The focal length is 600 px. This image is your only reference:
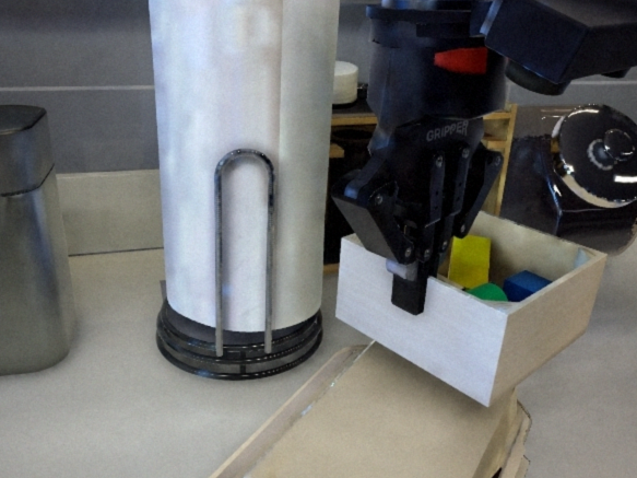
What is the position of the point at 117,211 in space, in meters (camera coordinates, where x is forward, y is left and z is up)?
(0.746, 0.253, 0.034)

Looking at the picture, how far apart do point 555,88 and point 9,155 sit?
15.45 inches

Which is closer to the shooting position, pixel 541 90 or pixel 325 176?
pixel 541 90

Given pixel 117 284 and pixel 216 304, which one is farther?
pixel 117 284

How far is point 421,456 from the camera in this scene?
1.160 ft

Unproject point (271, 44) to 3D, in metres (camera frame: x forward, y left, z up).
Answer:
(0.433, 0.034, 0.141)

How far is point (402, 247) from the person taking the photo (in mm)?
331

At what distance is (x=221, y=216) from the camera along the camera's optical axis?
1.533 ft

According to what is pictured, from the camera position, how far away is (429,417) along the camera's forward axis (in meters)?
0.39

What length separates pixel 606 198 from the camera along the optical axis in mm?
684

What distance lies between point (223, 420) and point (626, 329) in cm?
43.6

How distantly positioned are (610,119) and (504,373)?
1.597 feet

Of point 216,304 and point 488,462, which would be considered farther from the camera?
point 216,304

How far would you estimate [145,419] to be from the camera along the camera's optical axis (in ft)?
1.56

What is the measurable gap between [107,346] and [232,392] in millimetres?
143

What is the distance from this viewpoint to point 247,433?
0.47 metres

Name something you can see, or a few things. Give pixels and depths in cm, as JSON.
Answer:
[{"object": "black paper towel holder", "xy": [172, 322], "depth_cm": 56.4}]

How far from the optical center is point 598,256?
40.7cm
